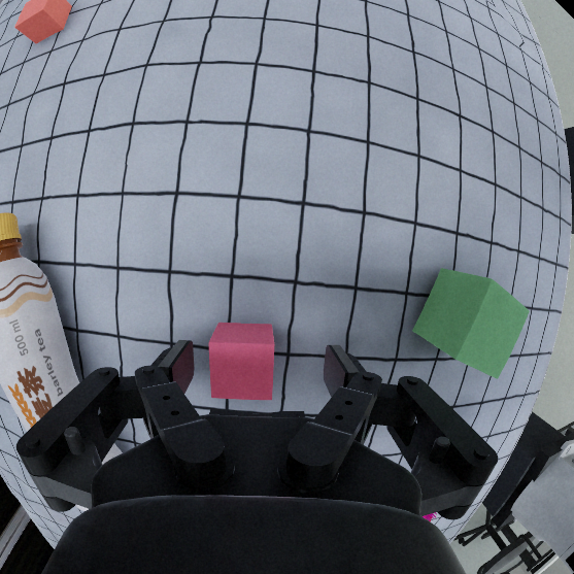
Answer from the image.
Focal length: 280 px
Of the two, the spot at pixel (532,420) and the pink cube seen at (236,363), the one nearest the camera is the pink cube seen at (236,363).
The straight-line distance between the green cube seen at (471,337) and the white drink bottle seen at (18,313) is 257 millimeters.
In this photo, of the spot at pixel (272,504) and the white drink bottle seen at (18,313), the one closer to the camera is the spot at pixel (272,504).
The depth at the spot at pixel (130,540) is 17 millimeters.
Weighing the spot at pixel (425,430) against the spot at pixel (462,348) for camera distance, the nearer is the spot at pixel (425,430).
Measured from the camera, the spot at pixel (382,397) is 101 millimeters away.
Looking through the camera, the green cube seen at (471,337) is about 131 millimeters away.
From the lens, the spot at pixel (465,298) is about 143 millimeters away.
